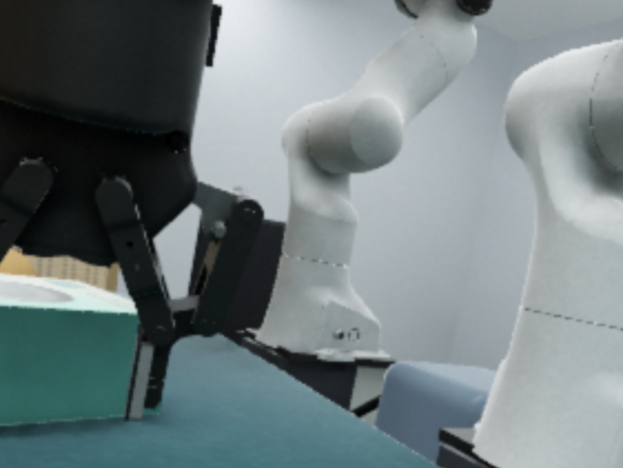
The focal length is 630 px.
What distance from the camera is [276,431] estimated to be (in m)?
0.528

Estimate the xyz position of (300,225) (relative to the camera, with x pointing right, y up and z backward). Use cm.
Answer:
(-1.4, 0.3, -95.6)

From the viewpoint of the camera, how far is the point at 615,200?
56.0 cm

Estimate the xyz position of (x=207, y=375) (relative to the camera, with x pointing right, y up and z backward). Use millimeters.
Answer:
(-115, -165, -691)

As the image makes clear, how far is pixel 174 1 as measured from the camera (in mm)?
206

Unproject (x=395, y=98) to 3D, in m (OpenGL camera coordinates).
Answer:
(0.126, 0.185, -0.955)

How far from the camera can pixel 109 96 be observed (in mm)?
202

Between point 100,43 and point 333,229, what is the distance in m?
0.760

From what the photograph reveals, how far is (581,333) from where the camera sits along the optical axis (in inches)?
20.09

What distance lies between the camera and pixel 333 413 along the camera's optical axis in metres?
0.624

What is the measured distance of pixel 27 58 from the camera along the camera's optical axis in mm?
196

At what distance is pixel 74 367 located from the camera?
0.463 meters

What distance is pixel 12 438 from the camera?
410 millimetres
